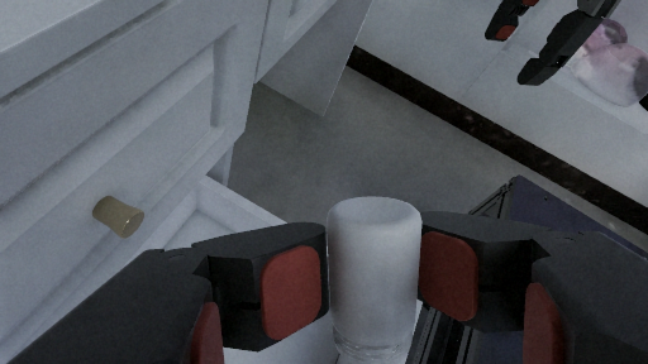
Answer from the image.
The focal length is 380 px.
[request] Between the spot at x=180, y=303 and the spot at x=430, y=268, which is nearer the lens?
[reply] The spot at x=180, y=303 is nearer.
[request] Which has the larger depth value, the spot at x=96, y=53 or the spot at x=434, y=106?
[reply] The farther one is the spot at x=434, y=106.
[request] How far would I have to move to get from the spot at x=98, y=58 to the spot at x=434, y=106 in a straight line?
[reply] It's about 131.7 cm.
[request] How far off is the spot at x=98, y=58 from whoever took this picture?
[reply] The spot at x=98, y=58 sits about 16.7 cm away.
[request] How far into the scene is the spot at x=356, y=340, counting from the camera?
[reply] Its depth is about 16.1 cm.
